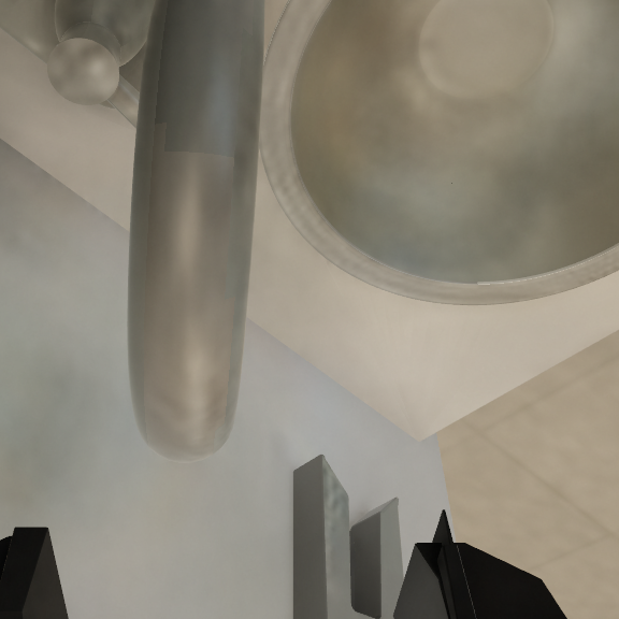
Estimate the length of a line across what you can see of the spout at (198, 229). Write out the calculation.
Actual span: about 1.9 cm
Edges: (130, 225), (253, 233)
Span in pixels = sqrt((253 - 130)^2 + (233 - 225)^2) = 123 px
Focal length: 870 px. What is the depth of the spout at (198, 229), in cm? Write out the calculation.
Distance from the camera = focal length * actual span / span in pixels = 870 * 1.9 / 123 = 13.4 cm
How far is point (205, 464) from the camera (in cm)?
27.7
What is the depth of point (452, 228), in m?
0.340
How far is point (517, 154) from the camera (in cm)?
34.1
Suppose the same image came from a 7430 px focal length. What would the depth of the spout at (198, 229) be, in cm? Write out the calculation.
Distance from the camera = focal length * actual span / span in pixels = 7430 * 1.9 / 123 = 114.8 cm
